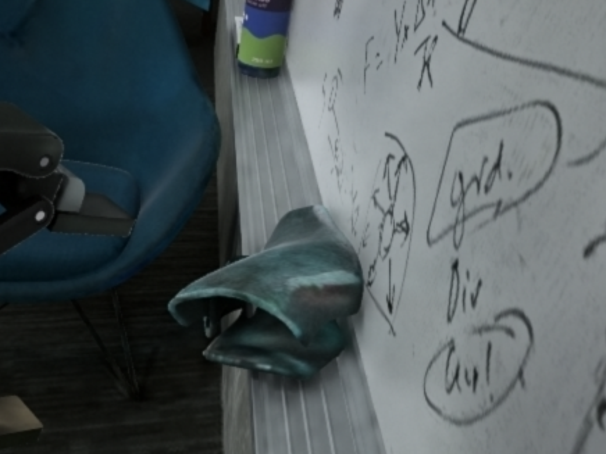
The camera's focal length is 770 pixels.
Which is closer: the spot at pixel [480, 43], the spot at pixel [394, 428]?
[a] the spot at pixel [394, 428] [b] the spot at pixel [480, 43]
b
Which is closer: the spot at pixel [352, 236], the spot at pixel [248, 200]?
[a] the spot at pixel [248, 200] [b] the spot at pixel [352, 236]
b
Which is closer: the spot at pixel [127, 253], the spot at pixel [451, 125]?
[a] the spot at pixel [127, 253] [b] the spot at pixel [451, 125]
b
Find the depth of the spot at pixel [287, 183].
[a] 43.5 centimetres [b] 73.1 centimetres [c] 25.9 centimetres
b
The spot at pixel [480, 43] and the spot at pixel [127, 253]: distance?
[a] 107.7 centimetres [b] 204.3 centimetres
a
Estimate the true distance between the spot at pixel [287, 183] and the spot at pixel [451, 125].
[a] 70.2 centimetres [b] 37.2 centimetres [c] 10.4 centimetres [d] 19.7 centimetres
b
